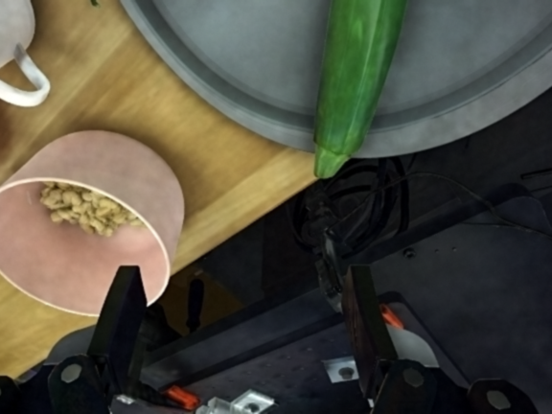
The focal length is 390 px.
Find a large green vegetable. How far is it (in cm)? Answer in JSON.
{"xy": [359, 80], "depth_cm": 22.6}
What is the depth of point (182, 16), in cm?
24.8
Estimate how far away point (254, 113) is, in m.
0.276
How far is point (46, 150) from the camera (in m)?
0.258
